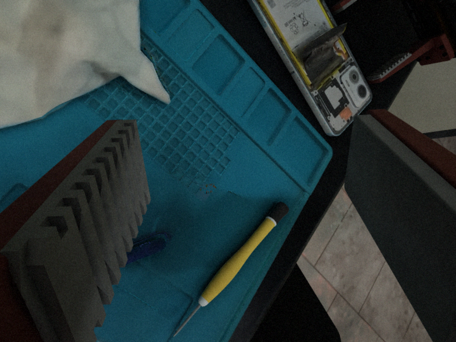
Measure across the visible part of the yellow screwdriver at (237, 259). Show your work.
True size ≈ 12.8 cm
Opposite edges: (174, 336), (284, 203)
Size in pixels = √((284 - 174)² + (336 - 203)²) = 173 px
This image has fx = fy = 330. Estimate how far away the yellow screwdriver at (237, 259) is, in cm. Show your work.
Depth = focal length × true size / size in pixels = 330 × 12.8 / 173 = 24.4 cm
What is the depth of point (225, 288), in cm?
25.5
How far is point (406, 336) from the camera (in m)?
1.48
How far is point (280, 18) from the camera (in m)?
0.28
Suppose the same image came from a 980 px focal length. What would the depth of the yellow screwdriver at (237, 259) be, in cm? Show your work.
Depth = focal length × true size / size in pixels = 980 × 12.8 / 173 = 72.5 cm
